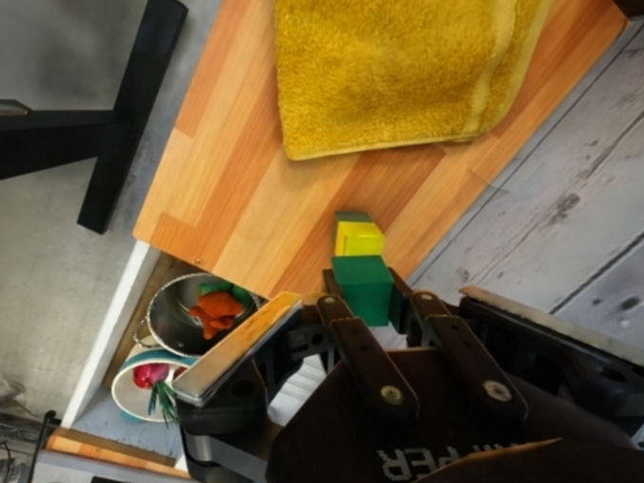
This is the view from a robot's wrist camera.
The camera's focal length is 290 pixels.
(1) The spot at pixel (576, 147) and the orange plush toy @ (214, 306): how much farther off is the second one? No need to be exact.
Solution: 13 centimeters.
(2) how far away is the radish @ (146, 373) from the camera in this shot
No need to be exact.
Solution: 37 centimeters.
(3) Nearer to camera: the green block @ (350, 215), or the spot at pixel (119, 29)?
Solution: The green block @ (350, 215).
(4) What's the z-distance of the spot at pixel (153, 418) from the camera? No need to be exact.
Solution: 40 centimeters.
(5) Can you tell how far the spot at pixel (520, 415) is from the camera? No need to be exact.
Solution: 7 centimeters.
